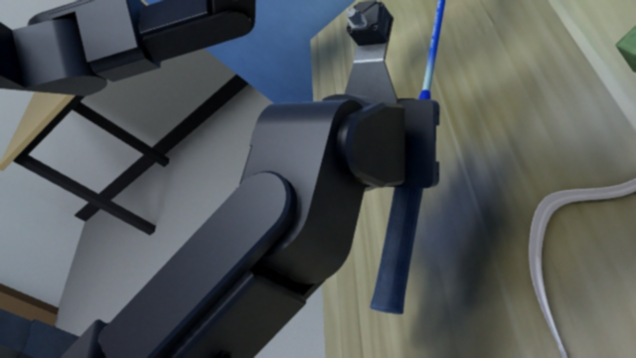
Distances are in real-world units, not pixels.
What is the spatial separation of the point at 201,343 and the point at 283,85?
2.558 ft

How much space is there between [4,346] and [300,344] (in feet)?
3.847

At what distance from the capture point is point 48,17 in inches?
33.18

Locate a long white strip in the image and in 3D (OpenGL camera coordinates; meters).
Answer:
[555, 204], at (0.193, -0.021, -0.490)

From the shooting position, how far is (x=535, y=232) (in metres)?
0.483

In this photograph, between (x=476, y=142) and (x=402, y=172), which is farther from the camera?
(x=476, y=142)

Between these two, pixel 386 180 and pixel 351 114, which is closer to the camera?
pixel 351 114

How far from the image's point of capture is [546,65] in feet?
1.930

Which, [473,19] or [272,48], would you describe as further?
[272,48]

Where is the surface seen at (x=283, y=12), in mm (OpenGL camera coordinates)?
(-55, 269, -972)

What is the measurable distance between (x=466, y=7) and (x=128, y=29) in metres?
0.451

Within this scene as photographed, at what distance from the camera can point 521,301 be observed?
0.474m

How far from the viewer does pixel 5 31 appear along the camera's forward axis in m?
0.810

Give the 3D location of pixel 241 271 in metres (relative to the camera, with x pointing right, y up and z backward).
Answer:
(-0.043, -0.052, -0.336)

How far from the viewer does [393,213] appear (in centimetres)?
51.4

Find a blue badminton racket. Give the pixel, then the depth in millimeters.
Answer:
[393,281], 491 millimeters

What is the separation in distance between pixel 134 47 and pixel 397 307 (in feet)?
1.778

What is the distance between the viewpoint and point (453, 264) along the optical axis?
54.2 centimetres

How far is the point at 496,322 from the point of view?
0.480 meters
